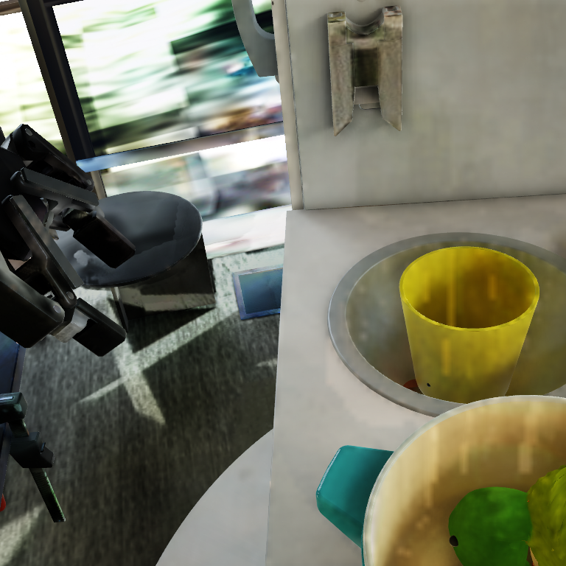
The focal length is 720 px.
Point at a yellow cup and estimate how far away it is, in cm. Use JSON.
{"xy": [452, 323], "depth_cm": 47.5}
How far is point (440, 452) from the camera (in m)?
0.279
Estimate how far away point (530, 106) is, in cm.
47.4
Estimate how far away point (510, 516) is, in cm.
25.8
